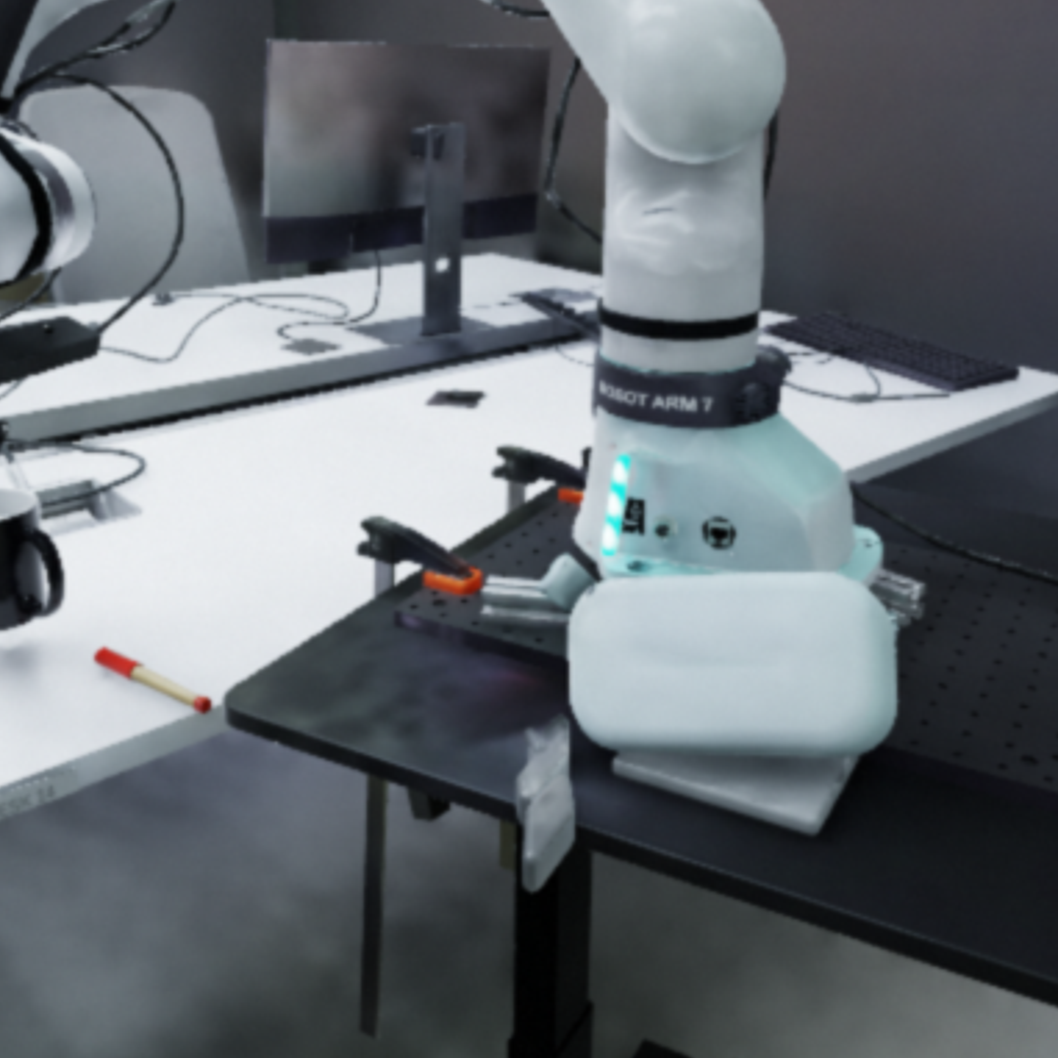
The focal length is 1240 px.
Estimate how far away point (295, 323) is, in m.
2.243
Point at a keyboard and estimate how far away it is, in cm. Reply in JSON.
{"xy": [873, 342], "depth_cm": 218.4}
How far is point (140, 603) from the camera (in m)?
1.160
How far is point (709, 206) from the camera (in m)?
0.834
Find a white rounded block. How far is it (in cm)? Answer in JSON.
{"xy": [787, 692], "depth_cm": 66.2}
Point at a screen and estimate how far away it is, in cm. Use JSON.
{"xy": [476, 140], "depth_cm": 218.0}
